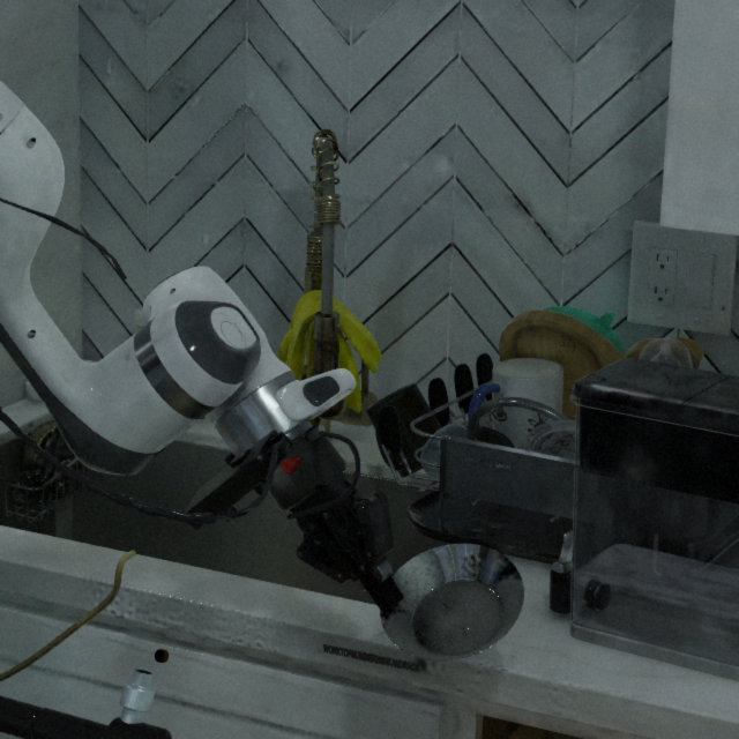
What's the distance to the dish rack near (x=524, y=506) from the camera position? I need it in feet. Depth: 6.9 ft.
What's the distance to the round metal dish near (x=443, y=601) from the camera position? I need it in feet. Depth: 6.0 ft.
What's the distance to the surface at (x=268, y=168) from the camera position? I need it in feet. Depth: 8.5 ft.
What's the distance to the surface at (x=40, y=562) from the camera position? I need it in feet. Depth: 6.8 ft.
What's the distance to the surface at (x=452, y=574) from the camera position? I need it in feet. Depth: 6.0 ft.
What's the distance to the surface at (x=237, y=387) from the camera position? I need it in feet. Depth: 5.7 ft.
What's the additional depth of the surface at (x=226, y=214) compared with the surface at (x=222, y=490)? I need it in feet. The surface at (x=226, y=214) is 2.9 ft farther back.
